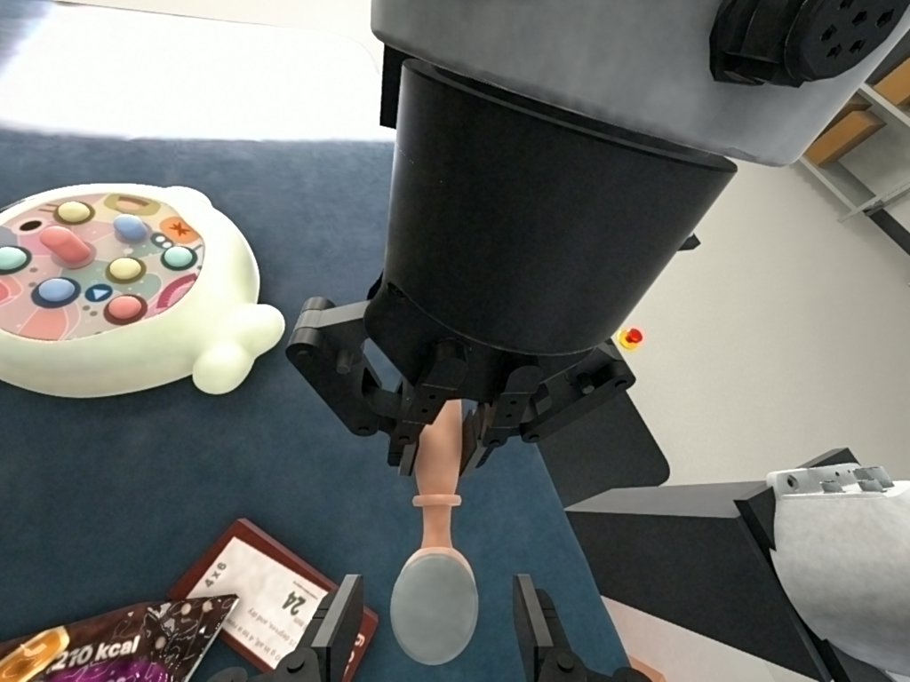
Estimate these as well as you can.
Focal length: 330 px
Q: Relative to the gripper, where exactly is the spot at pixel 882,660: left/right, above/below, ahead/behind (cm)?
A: right: 37.7, down: 16.0, forward: 14.2
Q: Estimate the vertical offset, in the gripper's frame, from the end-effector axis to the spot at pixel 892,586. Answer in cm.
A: down: 8.0
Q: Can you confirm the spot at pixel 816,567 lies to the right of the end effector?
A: Yes.
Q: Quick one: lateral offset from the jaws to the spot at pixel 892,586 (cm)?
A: right: 35.5
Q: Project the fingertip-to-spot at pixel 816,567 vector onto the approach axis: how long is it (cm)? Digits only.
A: 15.7
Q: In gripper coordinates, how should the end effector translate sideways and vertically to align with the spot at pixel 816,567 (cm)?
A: right: 33.9, down: 9.2
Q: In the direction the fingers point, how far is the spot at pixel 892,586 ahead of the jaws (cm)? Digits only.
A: 11.7
